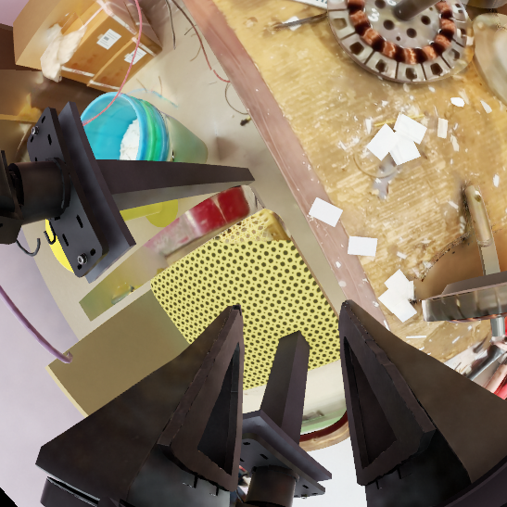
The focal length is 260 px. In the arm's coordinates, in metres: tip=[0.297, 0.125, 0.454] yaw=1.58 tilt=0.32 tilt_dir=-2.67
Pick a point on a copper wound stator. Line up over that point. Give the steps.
Copper wound stator: at (414, 31)
Spot straight below the gripper: (317, 200)
Error right in the picture ≈ 0.096 m
Error up in the picture ≈ 0.181 m
Picture right, in the arm's axes = (cos(yaw), sin(yaw)) = (cos(1.58), sin(1.58)) = (-0.009, 1.000)
Picture up, in the arm's axes = (-sin(yaw), cos(yaw)) = (-1.000, -0.009)
Move = error right * picture right + error up * picture up = 0.096 * (-0.009, 1.000) + 0.181 * (-1.000, -0.009) = (-0.182, 0.094) m
Target = tip + move = (0.297, 0.125) + (-0.182, 0.094) = (0.115, 0.219) m
Length of the move = sqrt((-0.182)^2 + 0.094^2) = 0.205 m
Lined up before moving (within 0.02 m)? 0.205 >= 0.02, so no
